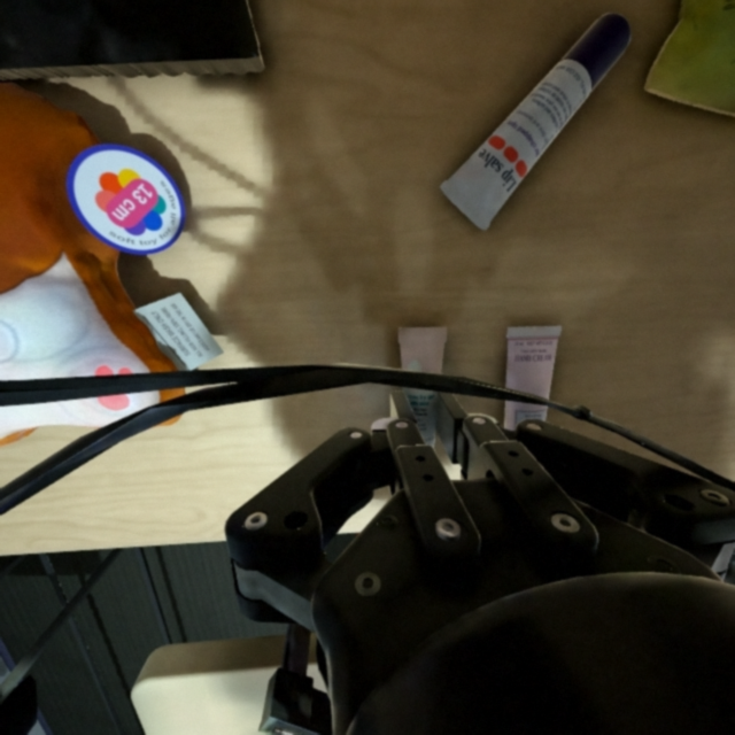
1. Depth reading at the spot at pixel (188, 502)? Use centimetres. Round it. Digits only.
20
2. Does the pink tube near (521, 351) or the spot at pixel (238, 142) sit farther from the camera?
pink tube near (521, 351)
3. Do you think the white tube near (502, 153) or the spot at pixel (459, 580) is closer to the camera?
spot at pixel (459, 580)
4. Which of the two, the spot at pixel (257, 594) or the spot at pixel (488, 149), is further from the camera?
spot at pixel (488, 149)
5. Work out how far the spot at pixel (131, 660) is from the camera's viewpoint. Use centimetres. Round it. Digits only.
131
